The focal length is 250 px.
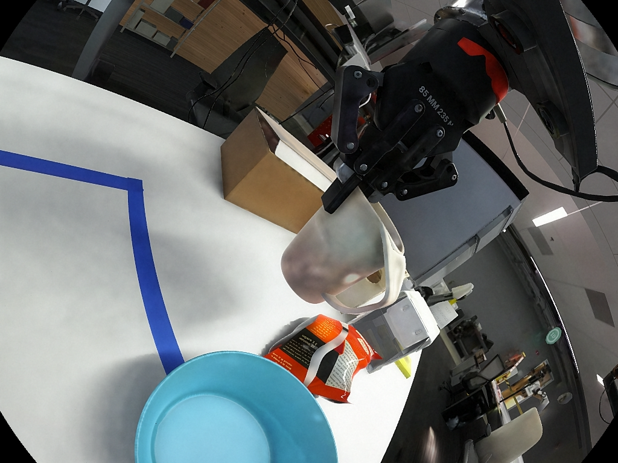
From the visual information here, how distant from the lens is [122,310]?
6.73 inches

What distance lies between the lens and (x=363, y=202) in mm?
173

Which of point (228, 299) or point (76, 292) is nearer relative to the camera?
point (76, 292)

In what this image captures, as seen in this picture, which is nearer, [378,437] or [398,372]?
[378,437]

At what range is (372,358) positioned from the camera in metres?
0.330

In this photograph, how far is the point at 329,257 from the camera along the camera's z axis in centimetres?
18.9

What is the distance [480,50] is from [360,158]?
0.114m

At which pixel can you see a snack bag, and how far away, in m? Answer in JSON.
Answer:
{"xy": [320, 359], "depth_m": 0.260}

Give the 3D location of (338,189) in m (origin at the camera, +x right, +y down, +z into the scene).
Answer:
(0.022, -0.031, 0.181)

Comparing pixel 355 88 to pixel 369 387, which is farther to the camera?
pixel 369 387

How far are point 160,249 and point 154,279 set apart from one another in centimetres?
4.3

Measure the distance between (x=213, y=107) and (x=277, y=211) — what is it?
1.208 meters

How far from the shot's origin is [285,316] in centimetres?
35.1

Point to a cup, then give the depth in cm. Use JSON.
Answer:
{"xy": [356, 246], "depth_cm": 17.9}

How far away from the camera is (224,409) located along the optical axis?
0.597 feet

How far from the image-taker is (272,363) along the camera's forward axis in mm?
191

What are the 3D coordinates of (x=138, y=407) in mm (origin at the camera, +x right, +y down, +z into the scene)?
(-136, 140, 127)

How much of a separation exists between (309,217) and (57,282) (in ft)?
1.496

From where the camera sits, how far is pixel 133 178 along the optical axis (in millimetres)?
269
